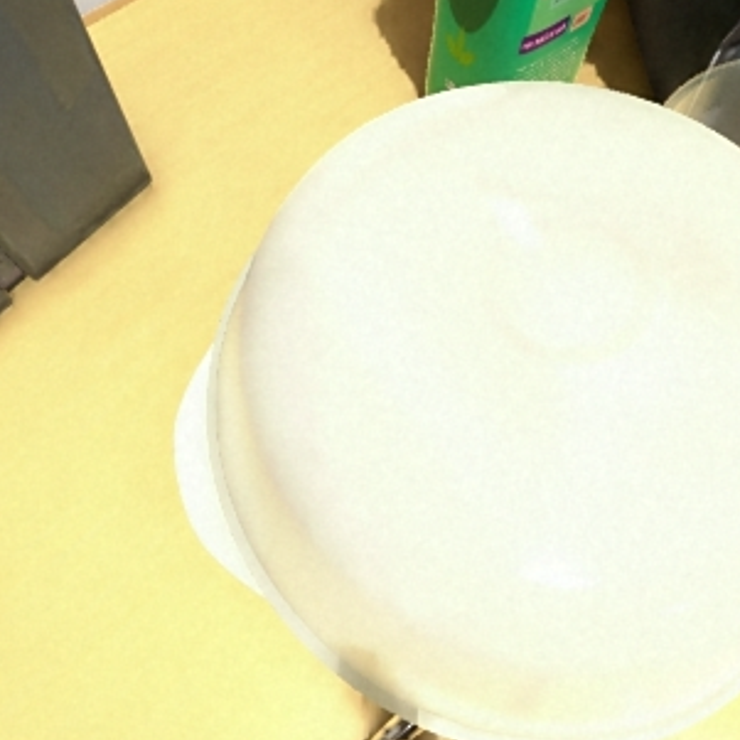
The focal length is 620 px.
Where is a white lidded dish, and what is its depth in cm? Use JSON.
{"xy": [633, 490], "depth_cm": 13.5}
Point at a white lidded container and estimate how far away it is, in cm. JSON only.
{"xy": [188, 446], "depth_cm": 20.6}
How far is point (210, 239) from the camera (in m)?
0.346
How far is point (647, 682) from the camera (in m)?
0.135
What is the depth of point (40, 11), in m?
0.248
